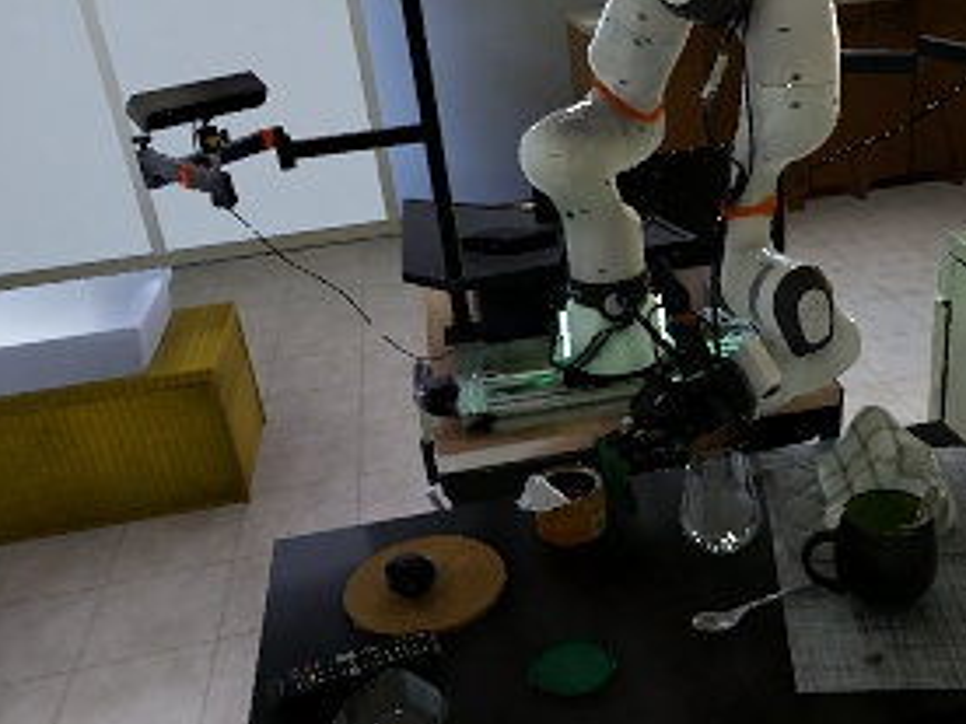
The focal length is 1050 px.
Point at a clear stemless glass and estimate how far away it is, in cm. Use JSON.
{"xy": [726, 522], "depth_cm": 115.9}
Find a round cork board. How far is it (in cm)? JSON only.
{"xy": [449, 603], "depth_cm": 115.3}
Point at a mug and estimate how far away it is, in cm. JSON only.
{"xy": [887, 554], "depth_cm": 102.6}
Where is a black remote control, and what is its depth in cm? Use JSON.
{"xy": [299, 690], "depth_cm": 103.0}
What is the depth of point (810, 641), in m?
1.057
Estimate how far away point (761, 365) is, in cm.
123.3
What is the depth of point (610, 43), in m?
1.314
